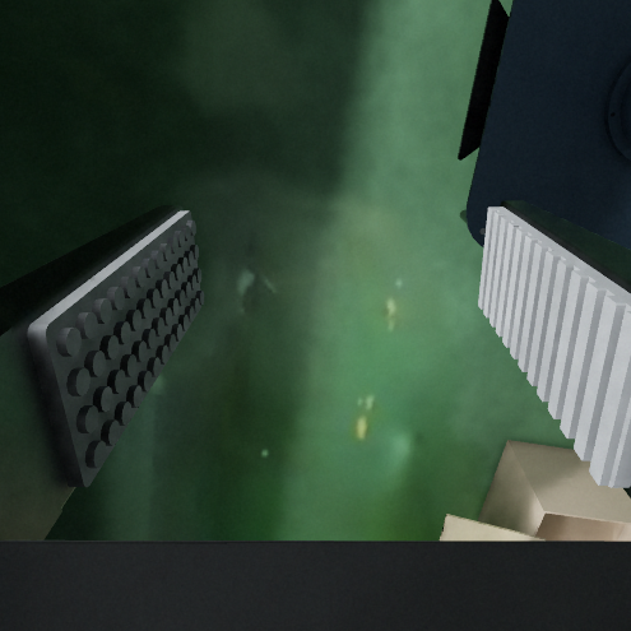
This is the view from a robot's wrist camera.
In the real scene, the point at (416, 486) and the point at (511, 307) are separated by 137.7 cm, point to point.
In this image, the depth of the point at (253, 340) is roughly 118.2 cm.
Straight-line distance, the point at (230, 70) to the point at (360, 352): 68.7 cm.
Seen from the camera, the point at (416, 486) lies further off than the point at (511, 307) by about 127.4 cm.
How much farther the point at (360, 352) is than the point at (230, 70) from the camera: 26.0 cm.
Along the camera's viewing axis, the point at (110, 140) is 99.2 cm out.
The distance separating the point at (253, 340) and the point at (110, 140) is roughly 54.0 cm.
